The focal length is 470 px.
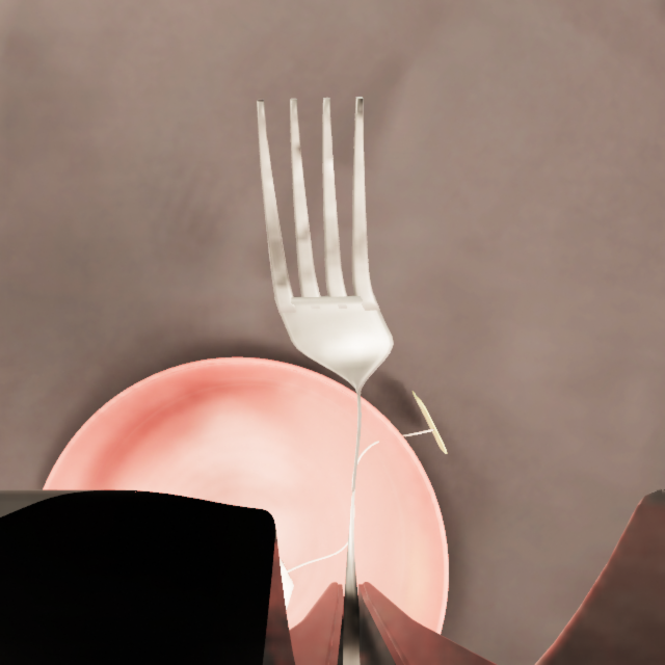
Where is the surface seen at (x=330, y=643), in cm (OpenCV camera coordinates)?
(0.0, 4.3, 6.6)

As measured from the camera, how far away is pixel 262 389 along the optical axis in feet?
0.716

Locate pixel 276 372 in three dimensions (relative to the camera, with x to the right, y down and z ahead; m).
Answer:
(-0.025, 0.018, 0.210)

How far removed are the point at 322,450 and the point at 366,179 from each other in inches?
5.00

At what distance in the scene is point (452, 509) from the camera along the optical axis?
0.726 feet

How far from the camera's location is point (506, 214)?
0.718ft

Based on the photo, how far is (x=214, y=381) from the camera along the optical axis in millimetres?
216

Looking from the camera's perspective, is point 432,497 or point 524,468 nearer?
point 432,497

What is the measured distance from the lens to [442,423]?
22.1 centimetres

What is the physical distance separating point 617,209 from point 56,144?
0.262 meters

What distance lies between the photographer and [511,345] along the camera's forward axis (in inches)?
8.65

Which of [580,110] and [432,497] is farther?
[580,110]

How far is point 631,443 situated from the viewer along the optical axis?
0.220 meters

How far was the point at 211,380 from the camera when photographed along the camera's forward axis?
21.6 centimetres

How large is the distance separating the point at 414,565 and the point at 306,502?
0.184ft

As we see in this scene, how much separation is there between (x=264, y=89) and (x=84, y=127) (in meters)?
0.086
